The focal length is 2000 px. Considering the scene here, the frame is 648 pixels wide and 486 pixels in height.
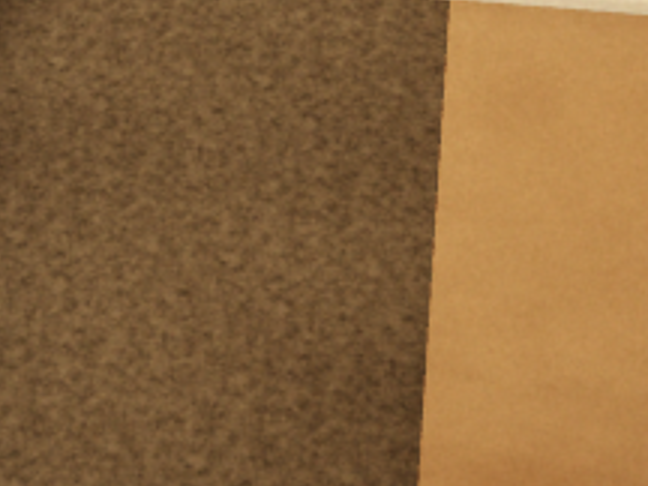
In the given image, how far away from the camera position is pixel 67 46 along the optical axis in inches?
60.85

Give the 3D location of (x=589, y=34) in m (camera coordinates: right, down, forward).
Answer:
(0.097, -0.077, 0.744)

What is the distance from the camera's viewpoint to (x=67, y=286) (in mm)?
1434

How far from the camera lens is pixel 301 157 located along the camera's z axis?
4.887 ft

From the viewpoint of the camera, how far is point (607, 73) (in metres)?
0.763

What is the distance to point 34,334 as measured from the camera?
4.639ft

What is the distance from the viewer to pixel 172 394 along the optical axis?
138.9 centimetres

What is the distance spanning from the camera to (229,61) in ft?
5.039

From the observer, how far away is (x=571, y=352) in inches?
37.43

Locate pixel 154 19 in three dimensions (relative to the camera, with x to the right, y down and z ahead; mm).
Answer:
(-132, -175, 1558)

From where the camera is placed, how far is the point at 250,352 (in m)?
1.406

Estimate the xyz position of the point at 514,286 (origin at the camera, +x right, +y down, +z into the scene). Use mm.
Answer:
(84, 19, 906)
